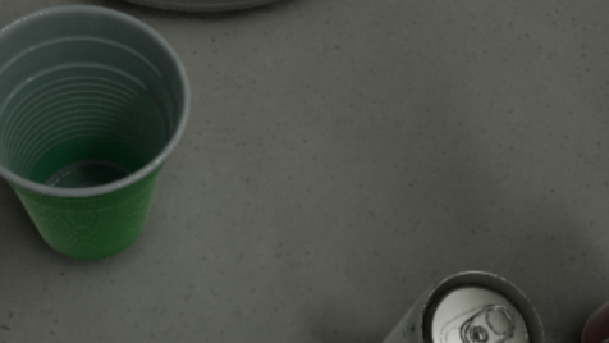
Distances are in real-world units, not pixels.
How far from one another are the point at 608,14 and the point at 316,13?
0.202 m

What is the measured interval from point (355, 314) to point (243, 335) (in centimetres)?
6.0

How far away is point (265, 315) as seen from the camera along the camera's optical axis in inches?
18.01

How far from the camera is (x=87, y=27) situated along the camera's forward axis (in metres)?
0.392

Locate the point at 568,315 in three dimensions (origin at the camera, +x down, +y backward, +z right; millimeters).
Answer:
(80, -484, 146)

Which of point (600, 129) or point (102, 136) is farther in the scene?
point (600, 129)

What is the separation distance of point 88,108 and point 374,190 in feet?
0.536

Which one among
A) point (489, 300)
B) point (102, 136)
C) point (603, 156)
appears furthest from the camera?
point (603, 156)

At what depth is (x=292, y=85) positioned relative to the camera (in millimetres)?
523

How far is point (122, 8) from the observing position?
20.82 inches

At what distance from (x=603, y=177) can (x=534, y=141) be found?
0.154 ft

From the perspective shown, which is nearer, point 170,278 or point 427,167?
point 170,278

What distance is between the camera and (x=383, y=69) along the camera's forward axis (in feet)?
1.767

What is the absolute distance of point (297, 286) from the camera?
0.467m

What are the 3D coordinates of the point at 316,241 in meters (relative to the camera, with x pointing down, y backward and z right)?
(0.038, -0.480, 0.007)

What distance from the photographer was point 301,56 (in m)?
0.533

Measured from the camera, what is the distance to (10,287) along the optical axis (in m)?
0.444
